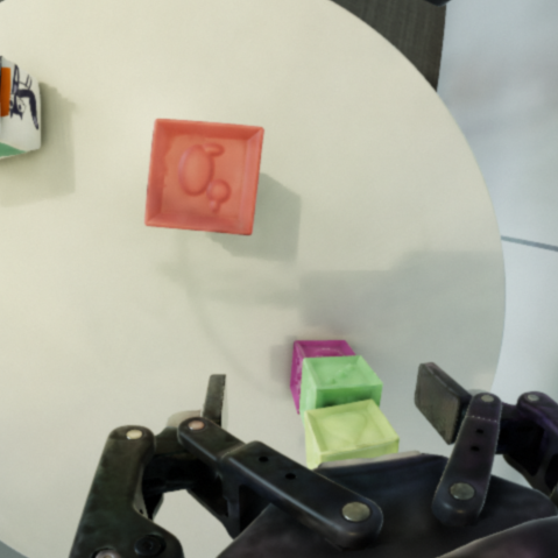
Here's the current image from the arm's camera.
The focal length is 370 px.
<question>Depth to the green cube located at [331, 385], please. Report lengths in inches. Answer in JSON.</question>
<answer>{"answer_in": 11}</answer>
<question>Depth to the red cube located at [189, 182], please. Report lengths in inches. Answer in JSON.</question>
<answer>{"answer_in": 7}</answer>
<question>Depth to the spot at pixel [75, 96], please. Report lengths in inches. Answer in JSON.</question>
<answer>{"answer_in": 11}</answer>
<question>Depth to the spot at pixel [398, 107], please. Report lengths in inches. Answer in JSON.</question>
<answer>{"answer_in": 13}</answer>
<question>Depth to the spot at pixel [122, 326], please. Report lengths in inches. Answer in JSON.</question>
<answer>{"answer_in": 13}</answer>
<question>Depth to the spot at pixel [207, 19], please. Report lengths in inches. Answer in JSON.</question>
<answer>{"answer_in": 11}</answer>
